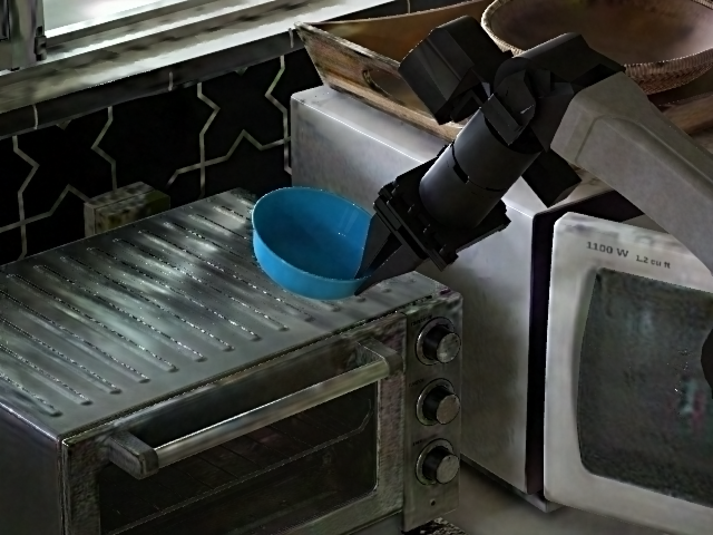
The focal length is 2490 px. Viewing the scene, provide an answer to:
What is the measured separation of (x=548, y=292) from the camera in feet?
7.335

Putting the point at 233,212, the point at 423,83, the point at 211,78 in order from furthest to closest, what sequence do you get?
the point at 211,78
the point at 233,212
the point at 423,83

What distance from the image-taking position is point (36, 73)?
7.955 ft

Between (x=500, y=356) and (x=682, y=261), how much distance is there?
9.13 inches

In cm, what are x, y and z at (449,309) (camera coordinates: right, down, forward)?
(8.1, 3.6, 216.6)

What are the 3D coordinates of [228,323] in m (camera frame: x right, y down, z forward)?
(-0.108, 0.048, 2.111)

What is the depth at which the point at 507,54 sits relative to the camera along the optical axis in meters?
1.883

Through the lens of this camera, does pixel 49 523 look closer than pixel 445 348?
Yes

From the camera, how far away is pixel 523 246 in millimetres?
2217

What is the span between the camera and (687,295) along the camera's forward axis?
7.006ft

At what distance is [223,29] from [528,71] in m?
0.789

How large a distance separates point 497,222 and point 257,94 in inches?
25.06

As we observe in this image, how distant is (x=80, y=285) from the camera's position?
85.97 inches

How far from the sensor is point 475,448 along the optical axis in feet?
7.739

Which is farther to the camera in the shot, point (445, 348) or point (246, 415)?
point (445, 348)

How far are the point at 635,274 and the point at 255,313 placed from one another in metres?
0.330

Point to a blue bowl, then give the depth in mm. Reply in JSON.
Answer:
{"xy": [305, 252], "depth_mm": 2040}

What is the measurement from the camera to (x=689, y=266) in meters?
2.127
